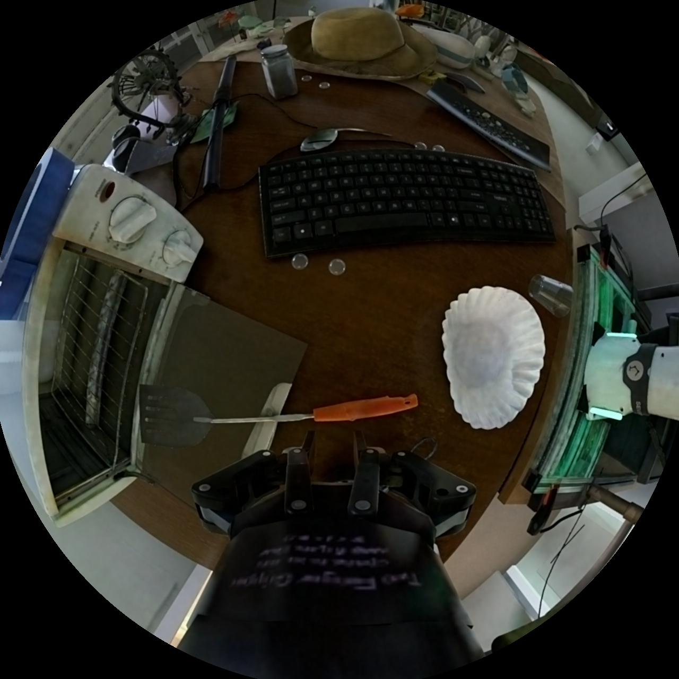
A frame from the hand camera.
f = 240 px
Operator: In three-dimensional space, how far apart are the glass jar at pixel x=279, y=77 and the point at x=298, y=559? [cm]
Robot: 51.3 centimetres
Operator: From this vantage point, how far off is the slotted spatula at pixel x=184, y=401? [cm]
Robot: 22.2 centimetres
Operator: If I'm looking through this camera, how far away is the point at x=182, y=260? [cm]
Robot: 22.0 centimetres
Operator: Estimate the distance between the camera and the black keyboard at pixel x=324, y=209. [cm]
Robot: 24.7 centimetres
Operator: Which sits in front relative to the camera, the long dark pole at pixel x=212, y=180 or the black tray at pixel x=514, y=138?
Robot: the long dark pole
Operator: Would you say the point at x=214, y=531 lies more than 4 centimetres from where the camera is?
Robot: yep
